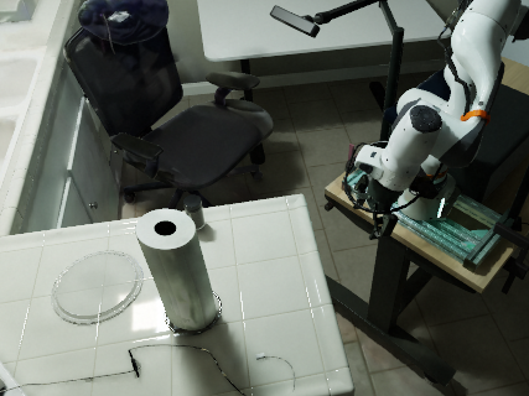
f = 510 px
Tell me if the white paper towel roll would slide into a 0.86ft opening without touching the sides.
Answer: Yes.
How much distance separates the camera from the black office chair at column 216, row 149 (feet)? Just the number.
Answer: 7.2
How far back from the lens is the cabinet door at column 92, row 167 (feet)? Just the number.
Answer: 7.0
